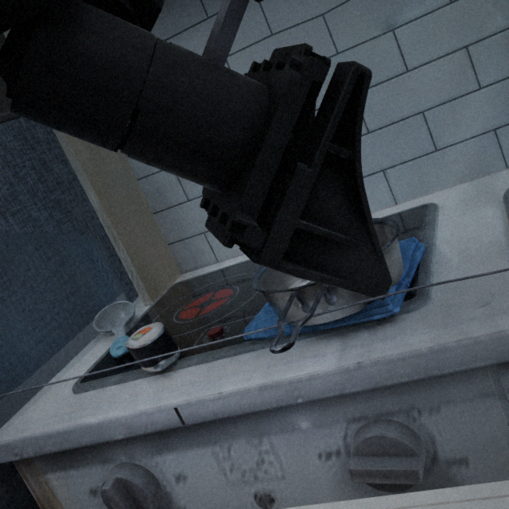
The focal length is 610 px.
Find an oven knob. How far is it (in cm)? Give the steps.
Position in the image: (379, 443)
Opposite edges: (350, 449), (424, 461)
Apparent size = √((424 − 350)² + (461 − 449)²) = 75 px
Physical size ≈ 4.0 cm
Depth = focal length × physical size ÷ apparent size = 610 × 4.0 ÷ 75 = 32.5 cm
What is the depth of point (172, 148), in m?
0.273
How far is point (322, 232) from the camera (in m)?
0.292
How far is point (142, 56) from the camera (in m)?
0.259
